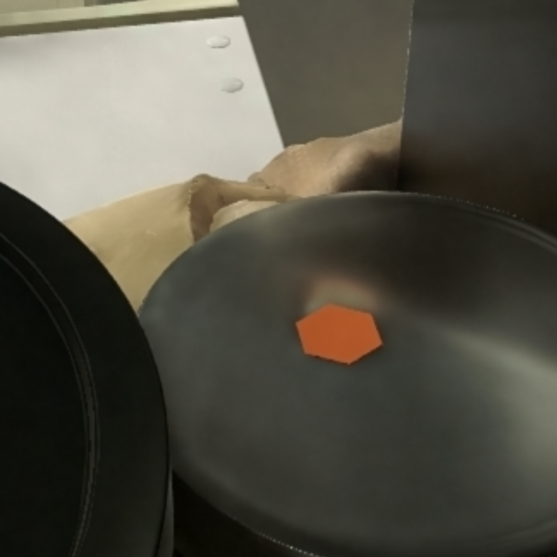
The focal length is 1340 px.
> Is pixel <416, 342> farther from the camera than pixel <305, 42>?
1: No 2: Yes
1
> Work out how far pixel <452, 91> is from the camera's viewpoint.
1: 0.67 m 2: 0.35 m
2
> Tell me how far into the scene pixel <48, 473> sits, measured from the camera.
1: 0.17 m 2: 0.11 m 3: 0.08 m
1
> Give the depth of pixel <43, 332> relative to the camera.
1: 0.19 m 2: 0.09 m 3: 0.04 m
1
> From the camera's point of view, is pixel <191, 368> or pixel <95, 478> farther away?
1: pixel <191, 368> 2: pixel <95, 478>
1
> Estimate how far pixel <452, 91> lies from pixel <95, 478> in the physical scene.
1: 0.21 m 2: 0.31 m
1
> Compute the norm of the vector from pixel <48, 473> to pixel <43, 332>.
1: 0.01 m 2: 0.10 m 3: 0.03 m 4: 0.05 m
3
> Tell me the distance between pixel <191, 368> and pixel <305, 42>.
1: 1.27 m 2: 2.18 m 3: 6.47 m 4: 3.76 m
1
